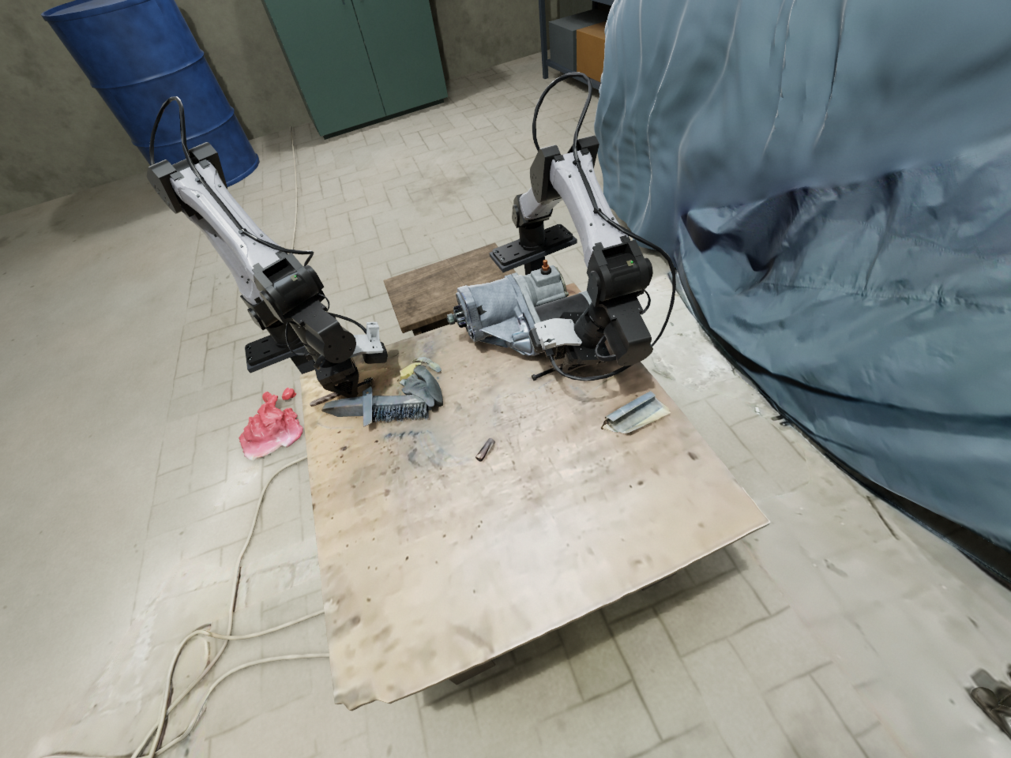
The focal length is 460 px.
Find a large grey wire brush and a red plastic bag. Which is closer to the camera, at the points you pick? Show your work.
Large grey wire brush: at (402, 404), depth ≈ 86.1 cm
Red plastic bag: at (264, 430), depth ≈ 145.3 cm
Compare the depths: 86.1 < 145.3
Answer: large grey wire brush
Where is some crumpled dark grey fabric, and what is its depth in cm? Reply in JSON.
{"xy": [411, 384], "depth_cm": 89.7}
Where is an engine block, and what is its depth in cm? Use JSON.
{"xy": [1001, 715], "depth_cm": 83.1}
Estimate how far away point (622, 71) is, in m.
1.582
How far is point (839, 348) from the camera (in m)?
1.015
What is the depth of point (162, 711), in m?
1.013
